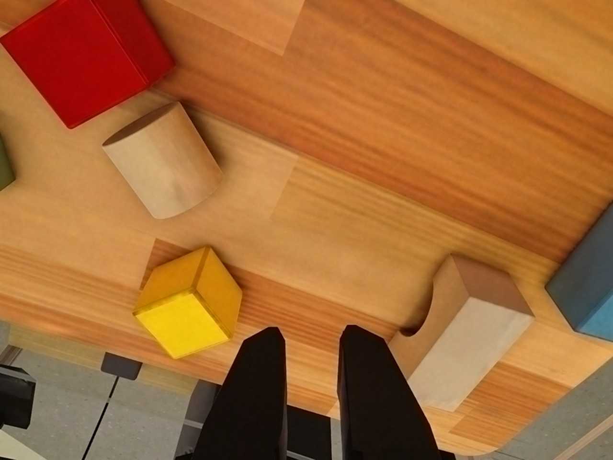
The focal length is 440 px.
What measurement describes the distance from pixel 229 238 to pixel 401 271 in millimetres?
77

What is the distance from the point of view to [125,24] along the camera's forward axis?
12.5 cm

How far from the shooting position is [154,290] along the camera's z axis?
6.96 inches

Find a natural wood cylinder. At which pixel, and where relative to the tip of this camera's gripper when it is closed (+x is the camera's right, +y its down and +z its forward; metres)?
(164, 134), offset (-0.046, -0.065, 0.011)

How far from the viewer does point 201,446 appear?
88 mm

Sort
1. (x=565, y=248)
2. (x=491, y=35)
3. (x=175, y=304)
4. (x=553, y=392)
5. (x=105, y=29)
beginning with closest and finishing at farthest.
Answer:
(x=105, y=29)
(x=491, y=35)
(x=175, y=304)
(x=565, y=248)
(x=553, y=392)

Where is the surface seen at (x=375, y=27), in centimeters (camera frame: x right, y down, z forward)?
(2.2, -6.5, 14.3)

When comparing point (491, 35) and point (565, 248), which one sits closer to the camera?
point (491, 35)

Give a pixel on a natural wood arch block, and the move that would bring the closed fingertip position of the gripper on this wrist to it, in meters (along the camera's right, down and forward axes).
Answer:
(469, 328), offset (0.062, 0.003, 0.047)

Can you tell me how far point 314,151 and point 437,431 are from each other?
0.187 meters

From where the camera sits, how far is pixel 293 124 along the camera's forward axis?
161 mm

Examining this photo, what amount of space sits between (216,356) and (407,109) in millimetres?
151

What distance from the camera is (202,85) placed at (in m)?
0.154

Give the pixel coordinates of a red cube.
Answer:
(89,38)

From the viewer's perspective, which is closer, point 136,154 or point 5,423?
point 136,154

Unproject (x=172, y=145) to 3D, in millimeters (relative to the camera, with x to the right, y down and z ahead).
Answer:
(-42, -27, 139)

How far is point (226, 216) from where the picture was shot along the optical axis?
0.182 metres

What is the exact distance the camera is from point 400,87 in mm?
153

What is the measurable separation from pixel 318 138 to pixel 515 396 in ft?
0.593

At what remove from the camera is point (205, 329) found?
174mm

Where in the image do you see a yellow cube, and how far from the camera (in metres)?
(202, 311), 0.169 metres
